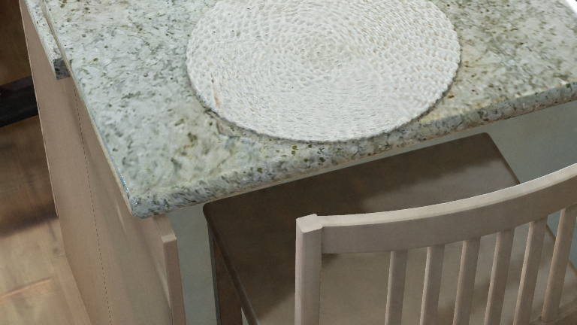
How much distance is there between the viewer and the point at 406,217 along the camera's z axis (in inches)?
79.78

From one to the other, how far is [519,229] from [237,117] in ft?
1.690

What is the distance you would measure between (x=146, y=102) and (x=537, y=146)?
2.809 ft

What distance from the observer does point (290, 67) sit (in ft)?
7.811

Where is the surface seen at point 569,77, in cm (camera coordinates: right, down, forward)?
(38.3, -11.5, 235.0)

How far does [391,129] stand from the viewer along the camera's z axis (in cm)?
227.9

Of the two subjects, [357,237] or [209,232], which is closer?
[357,237]

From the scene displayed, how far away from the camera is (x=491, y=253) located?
8.312ft

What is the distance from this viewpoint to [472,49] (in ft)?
7.883

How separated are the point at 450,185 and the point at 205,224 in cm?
41.0

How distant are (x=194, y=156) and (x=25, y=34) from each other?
962 mm

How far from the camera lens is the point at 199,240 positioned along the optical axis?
109.99 inches

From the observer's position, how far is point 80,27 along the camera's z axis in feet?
8.106

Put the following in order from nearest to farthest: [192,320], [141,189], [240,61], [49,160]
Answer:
[141,189] < [240,61] < [192,320] < [49,160]

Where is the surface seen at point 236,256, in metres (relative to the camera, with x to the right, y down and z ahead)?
(-0.077, 0.140, 2.546)

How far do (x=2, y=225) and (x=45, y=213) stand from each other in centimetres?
9.2

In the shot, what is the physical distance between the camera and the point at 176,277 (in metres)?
2.242

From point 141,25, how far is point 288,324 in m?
0.477

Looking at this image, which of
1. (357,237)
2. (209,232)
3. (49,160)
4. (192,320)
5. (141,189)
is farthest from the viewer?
(49,160)

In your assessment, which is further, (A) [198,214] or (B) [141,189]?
(A) [198,214]

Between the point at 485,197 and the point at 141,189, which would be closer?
the point at 485,197

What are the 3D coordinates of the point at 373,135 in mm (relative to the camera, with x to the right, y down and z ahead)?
(113, -35, 2273)

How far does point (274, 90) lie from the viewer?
92.31 inches
